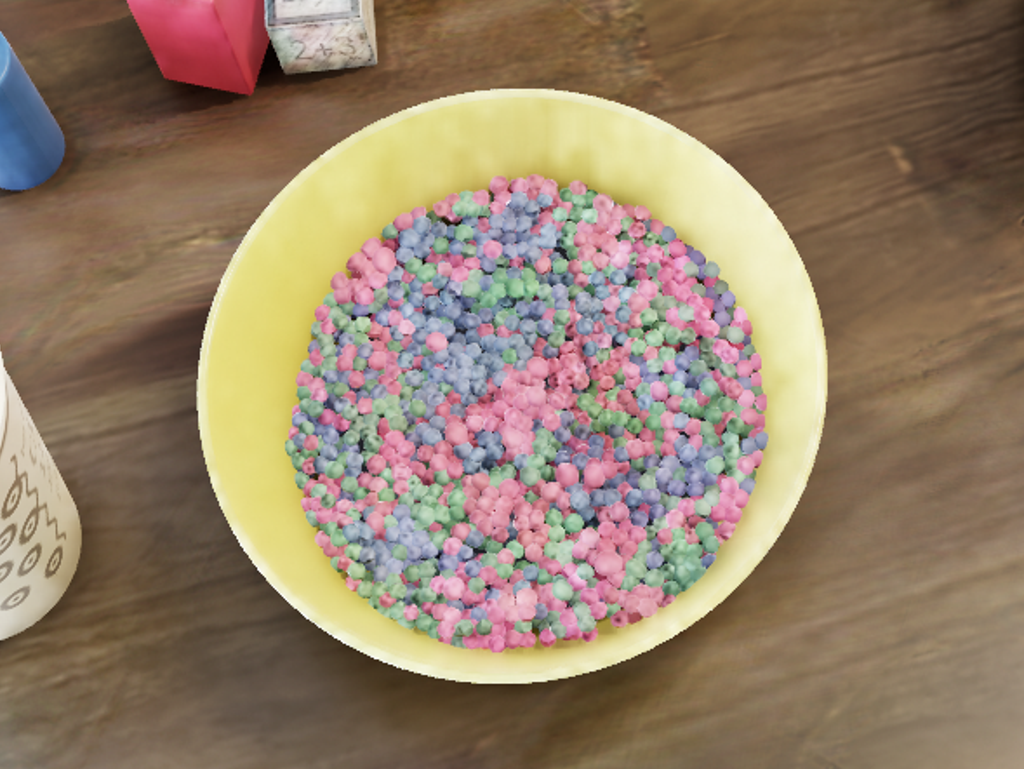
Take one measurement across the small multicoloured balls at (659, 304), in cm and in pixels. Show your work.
Real span ≈ 3.8 cm
Edges: (612, 336), (718, 265)
Span in pixels = √((718 - 612)² + (336 - 265)²) = 128 px
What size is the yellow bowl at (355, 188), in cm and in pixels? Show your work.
Real span ≈ 17.5 cm
Edges: (198, 386), (827, 386)
Span in pixels = 827 - 198 = 629 px
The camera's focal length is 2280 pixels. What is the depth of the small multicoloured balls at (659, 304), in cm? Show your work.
Distance = focal length · real span / span in pixels = 2280 · 3.8 / 128 = 67.7 cm
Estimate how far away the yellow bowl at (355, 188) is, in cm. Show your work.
Distance = focal length · real span / span in pixels = 2280 · 17.5 / 629 = 63.4 cm
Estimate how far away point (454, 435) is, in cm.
66.0
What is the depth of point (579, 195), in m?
0.68
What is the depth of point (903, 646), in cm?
67.3
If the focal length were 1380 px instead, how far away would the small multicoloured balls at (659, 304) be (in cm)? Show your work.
Distance = focal length · real span / span in pixels = 1380 · 3.8 / 128 = 41.0 cm
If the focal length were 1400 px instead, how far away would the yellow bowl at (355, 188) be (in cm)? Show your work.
Distance = focal length · real span / span in pixels = 1400 · 17.5 / 629 = 39.0 cm
